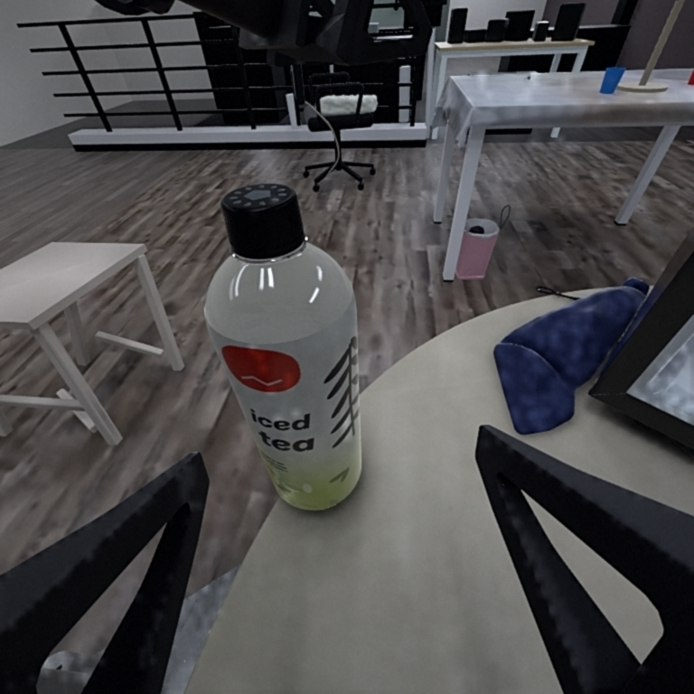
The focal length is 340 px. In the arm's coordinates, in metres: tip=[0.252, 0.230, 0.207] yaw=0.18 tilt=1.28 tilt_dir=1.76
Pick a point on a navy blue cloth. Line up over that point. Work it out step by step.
Navy blue cloth: pixel (523, 356)
Spot straight below the gripper: (355, 583)
Gap right in the image ≈ 0.184 m
Gap up in the image ≈ 0.173 m
Image right, in the arm's axes = (cos(yaw), sin(yaw)) = (cos(0.18), sin(0.18)) = (0.984, 0.179)
Image up, in the arm's axes = (-sin(yaw), cos(yaw)) = (-0.179, 0.984)
Move = gap right × image right + gap up × image up = 0.184 × (0.984, 0.179) + 0.173 × (-0.179, 0.984) = (0.150, 0.203) m
Goal = tip + move = (0.252, 0.230) + (0.150, 0.203) = (0.402, 0.433) m
Distance to move = √(0.150² + 0.203²) = 0.252 m
Lined up before the move (within 0.02 m)? 0.252 ≥ 0.02, so no
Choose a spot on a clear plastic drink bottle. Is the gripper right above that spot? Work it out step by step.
Clear plastic drink bottle: pixel (293, 370)
Spot straight below the gripper: (355, 583)
Gap right in the image ≈ -0.019 m
Gap up in the image ≈ 0.046 m
Image right, in the arm's axes = (cos(yaw), sin(yaw)) = (cos(0.18), sin(0.18)) = (0.984, 0.179)
Image up, in the arm's axes = (-sin(yaw), cos(yaw)) = (-0.179, 0.984)
Move = gap right × image right + gap up × image up = -0.019 × (0.984, 0.179) + 0.046 × (-0.179, 0.984) = (-0.027, 0.042) m
Goal = tip + move = (0.252, 0.230) + (-0.027, 0.042) = (0.225, 0.272) m
Distance to move = √((-0.027)² + 0.042²) = 0.050 m
Lined up (within 0.02 m)? 0.050 ≥ 0.02, so no
